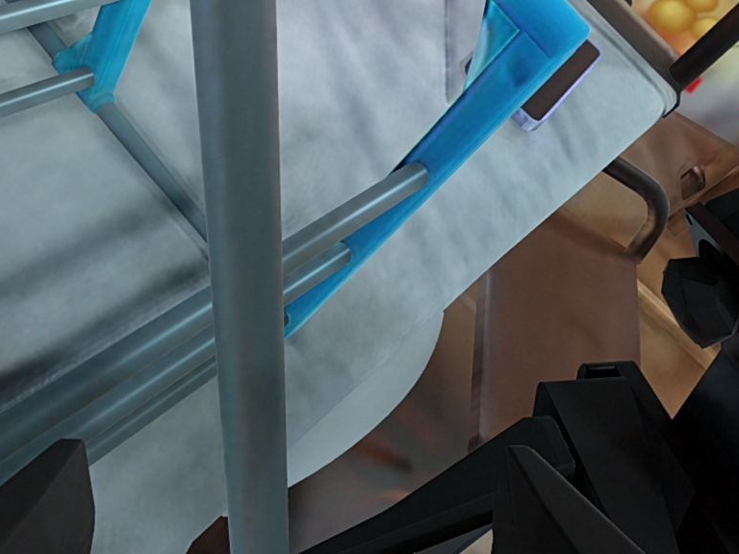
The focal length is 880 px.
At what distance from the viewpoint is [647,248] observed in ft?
2.827

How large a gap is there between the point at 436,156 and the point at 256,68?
10.05 inches

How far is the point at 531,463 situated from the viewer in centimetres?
10.1

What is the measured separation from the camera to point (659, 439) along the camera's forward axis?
0.688 feet

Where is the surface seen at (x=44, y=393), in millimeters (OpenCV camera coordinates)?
(-94, 34, 251)

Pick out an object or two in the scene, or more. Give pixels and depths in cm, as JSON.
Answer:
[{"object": "rack", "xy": [260, 521], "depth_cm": 17.6}]

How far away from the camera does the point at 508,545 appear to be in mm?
105

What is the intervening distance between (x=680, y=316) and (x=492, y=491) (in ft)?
0.204

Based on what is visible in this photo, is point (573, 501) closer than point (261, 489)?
Yes

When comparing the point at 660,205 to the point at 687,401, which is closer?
the point at 687,401

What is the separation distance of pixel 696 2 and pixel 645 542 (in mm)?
1607

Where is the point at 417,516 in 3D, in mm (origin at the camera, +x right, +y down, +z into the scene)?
(11, 55, 203)

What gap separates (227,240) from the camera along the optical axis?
0.142 metres

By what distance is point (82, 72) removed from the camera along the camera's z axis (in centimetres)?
49.4

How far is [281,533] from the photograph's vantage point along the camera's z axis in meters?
0.181

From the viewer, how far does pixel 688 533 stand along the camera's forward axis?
0.200 metres

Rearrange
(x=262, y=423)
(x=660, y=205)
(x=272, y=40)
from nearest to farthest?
(x=272, y=40) → (x=262, y=423) → (x=660, y=205)

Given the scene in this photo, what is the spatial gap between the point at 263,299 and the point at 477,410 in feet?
1.802
